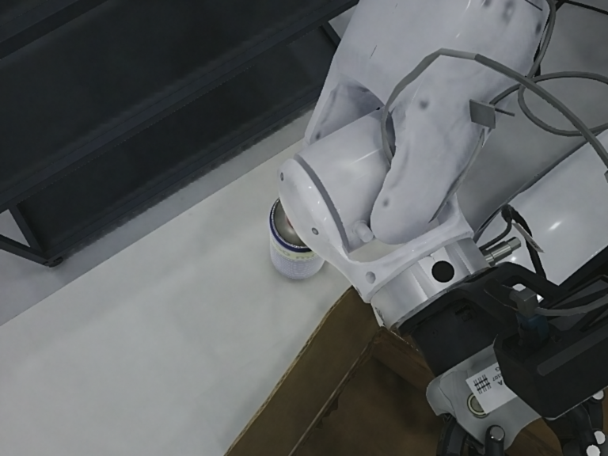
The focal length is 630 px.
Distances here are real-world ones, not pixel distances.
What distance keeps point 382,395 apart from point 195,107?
0.865 metres

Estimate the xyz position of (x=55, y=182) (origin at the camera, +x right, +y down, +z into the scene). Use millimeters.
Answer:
(-525, -96, 1328)

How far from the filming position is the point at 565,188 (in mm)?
1050

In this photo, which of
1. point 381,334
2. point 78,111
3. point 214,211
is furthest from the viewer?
point 78,111

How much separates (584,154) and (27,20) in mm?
880

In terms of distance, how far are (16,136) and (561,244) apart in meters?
0.886

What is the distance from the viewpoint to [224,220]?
0.762m

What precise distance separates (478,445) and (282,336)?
37.7 cm

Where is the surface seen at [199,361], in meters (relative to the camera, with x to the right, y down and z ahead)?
(-0.119, 0.153, 0.718)

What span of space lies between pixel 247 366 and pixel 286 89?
2.675 ft

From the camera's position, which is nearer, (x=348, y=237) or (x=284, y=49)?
(x=348, y=237)

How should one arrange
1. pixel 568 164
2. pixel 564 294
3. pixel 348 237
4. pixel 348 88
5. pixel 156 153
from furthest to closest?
pixel 156 153, pixel 568 164, pixel 348 88, pixel 348 237, pixel 564 294

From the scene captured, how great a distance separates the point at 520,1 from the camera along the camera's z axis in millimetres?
333

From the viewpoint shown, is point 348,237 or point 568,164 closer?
point 348,237

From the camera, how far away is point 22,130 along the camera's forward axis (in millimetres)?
993

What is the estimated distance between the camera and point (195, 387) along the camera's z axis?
27.98 inches

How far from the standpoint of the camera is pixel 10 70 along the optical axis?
101.2cm

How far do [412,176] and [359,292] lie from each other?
84 millimetres

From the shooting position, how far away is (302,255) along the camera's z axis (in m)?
0.612

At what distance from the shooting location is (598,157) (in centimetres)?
106.2

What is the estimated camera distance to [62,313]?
725mm

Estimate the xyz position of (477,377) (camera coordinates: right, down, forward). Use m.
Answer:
(0.099, 0.085, 0.359)

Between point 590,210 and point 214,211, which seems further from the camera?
point 590,210
